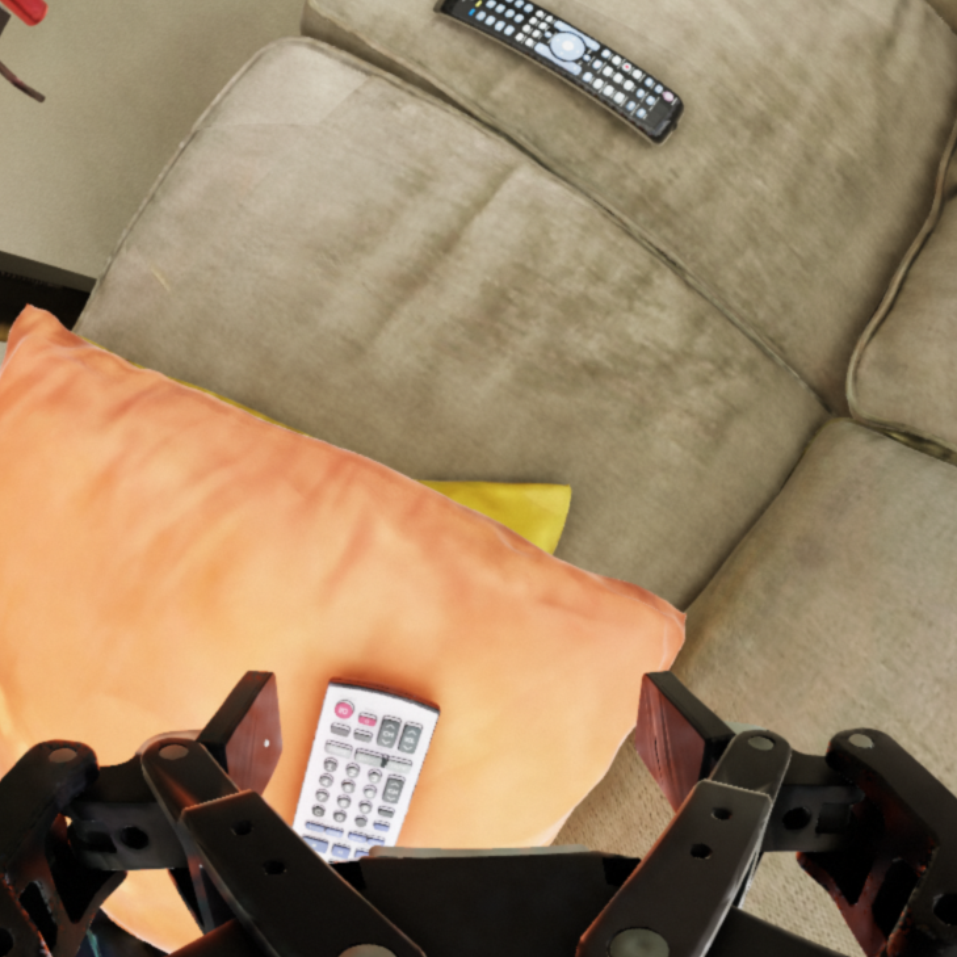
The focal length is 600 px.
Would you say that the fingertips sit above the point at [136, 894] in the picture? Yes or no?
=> yes
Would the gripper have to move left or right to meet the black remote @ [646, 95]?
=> right
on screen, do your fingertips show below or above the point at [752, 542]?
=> below
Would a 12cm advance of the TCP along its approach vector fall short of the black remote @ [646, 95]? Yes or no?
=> yes
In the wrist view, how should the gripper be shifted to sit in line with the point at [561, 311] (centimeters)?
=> 8.5 right / 15.4 up
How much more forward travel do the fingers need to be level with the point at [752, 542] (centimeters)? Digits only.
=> 26.8
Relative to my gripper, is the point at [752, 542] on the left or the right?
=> right
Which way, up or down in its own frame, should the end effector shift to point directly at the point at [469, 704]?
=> down
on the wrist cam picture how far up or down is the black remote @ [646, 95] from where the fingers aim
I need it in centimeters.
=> 32.4 up
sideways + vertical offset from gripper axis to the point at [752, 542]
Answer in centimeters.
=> 23.4 right / 1.4 down
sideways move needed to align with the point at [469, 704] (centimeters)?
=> 0.9 right
